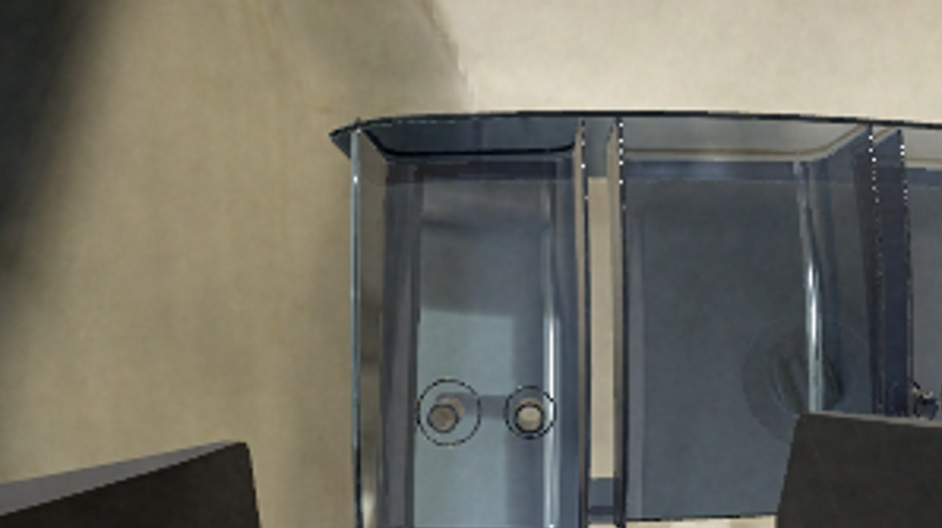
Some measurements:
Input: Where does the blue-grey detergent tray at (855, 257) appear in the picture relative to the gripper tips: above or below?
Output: above
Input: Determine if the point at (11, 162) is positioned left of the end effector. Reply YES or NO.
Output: YES
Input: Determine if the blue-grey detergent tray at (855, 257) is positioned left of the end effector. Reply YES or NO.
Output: NO
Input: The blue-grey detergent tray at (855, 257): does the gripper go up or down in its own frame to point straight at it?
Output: down
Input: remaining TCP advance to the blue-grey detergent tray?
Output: 154 mm
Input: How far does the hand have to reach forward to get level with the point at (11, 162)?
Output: 101 mm
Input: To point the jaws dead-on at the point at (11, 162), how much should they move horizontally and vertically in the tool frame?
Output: left: 118 mm, up: 26 mm
